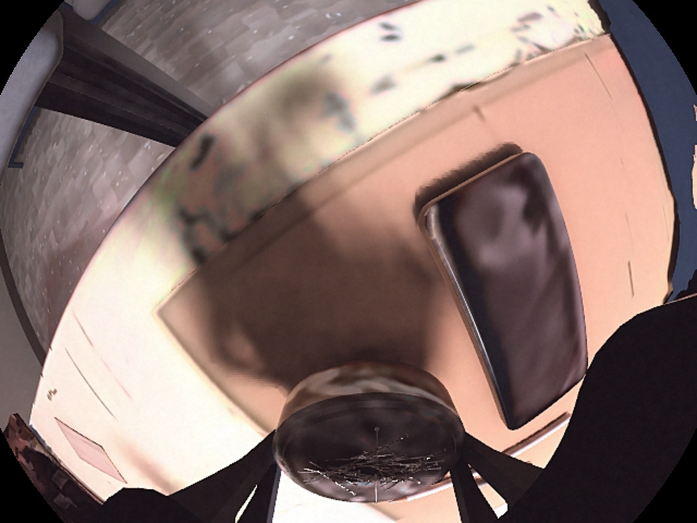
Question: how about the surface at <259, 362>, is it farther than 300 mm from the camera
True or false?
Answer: false

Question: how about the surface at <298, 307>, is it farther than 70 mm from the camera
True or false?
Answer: true

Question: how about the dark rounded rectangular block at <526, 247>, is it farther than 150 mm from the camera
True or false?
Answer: false

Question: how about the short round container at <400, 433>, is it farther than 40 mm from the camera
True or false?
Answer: true

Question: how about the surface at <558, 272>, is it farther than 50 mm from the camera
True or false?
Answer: true

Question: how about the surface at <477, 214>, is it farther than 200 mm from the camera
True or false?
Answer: false

